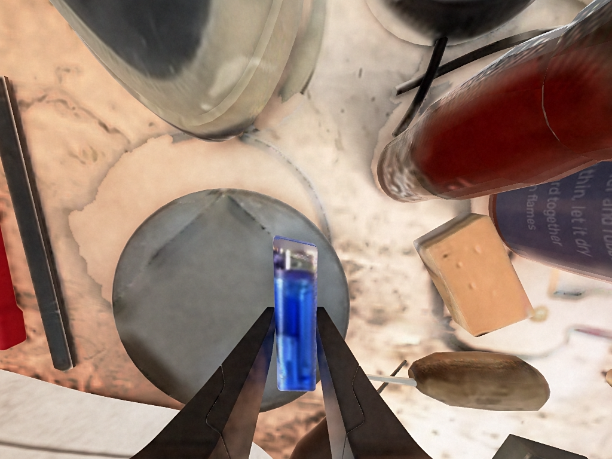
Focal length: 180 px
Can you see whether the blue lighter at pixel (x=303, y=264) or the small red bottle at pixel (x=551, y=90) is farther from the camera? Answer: The blue lighter
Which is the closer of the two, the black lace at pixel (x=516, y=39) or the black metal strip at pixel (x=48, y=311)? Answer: The black lace
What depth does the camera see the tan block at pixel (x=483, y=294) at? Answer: Approximately 97 mm
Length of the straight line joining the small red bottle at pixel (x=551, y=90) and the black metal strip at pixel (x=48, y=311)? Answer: Approximately 230 mm
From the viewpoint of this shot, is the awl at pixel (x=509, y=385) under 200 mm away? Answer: Yep
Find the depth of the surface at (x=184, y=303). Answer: Approximately 103 mm
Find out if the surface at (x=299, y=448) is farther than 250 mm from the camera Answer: Nope
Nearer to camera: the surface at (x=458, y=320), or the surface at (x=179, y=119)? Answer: The surface at (x=179, y=119)
